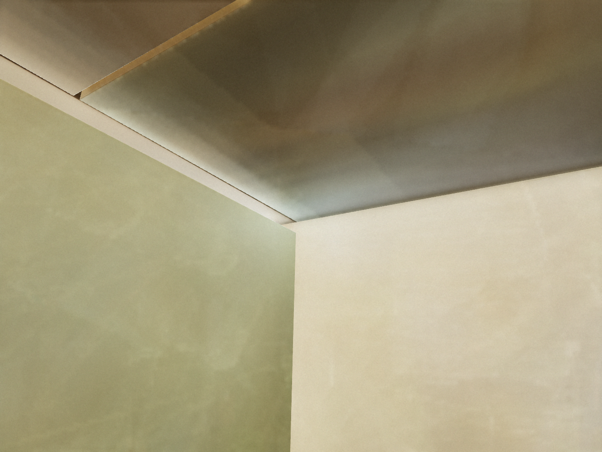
pixel (343, 228) depth: 63.4 cm
farthest of pixel (12, 24) and pixel (289, 381): Pixel (289, 381)
direct distance pixel (66, 128)–pixel (533, 4): 40.1 cm
pixel (420, 41) camera distance: 28.7 cm
more distant of pixel (377, 227) / pixel (533, 4): Pixel (377, 227)
d(pixel (289, 381), pixel (377, 227)): 29.2 cm
pixel (66, 128) distance to camera: 34.2 cm
